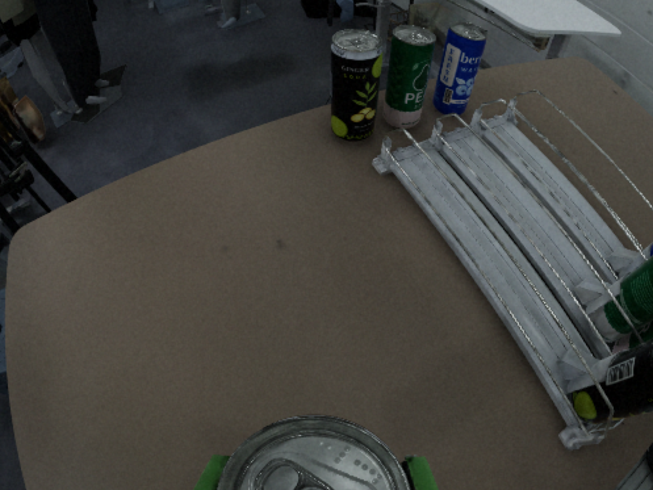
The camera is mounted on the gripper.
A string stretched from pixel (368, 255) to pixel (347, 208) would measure 6.2 centimetres.
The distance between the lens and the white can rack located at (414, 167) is 40.2 centimetres.
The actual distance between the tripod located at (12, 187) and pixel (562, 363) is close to 132.8 centimetres.
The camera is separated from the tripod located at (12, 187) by 79.0 centimetres.
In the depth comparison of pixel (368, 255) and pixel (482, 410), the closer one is pixel (482, 410).
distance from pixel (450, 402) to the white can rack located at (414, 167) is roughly 26.1 centimetres
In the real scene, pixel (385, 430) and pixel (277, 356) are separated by 11.4 centimetres, point to point.
